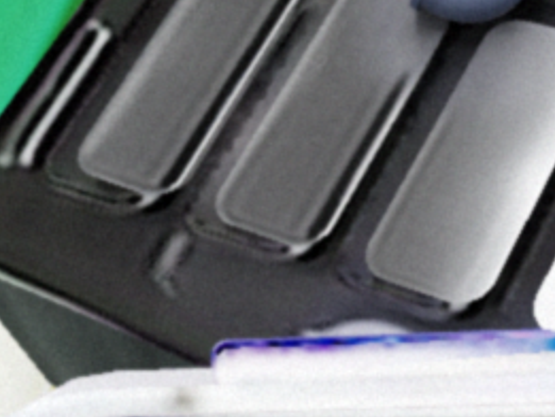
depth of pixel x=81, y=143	30 centimetres.
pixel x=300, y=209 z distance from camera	28 centimetres.
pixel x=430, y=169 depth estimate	28 centimetres.
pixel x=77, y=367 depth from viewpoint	31 centimetres.
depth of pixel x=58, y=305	28 centimetres.
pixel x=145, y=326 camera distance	27 centimetres.
